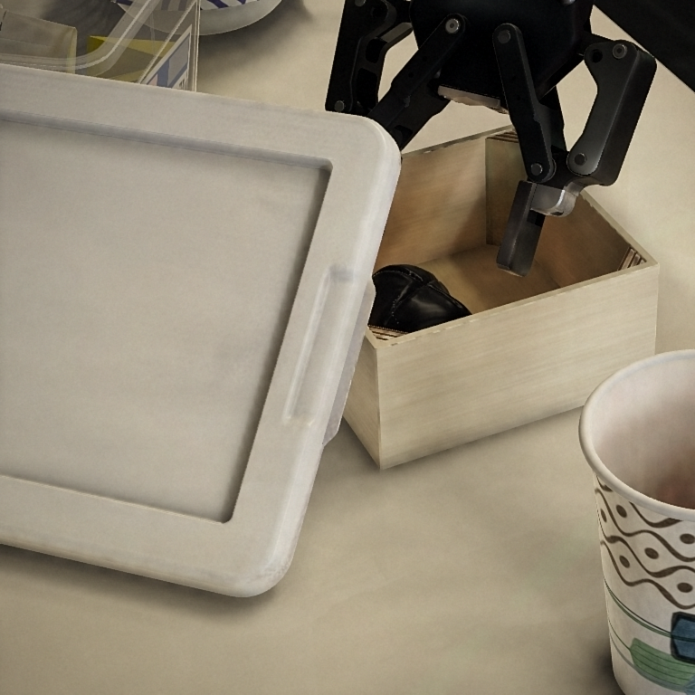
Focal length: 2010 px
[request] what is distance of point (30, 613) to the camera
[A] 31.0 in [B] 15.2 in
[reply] A
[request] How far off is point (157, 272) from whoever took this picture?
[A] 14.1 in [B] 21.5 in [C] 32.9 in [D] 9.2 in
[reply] C
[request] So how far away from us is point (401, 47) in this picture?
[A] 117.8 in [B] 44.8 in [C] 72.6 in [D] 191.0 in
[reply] B
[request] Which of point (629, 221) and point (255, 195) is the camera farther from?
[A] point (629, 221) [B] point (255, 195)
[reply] A
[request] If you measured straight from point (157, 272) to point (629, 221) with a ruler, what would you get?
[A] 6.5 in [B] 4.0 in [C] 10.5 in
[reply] C
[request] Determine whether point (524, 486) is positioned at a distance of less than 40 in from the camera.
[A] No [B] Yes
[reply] B
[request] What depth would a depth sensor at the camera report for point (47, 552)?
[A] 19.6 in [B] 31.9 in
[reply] B
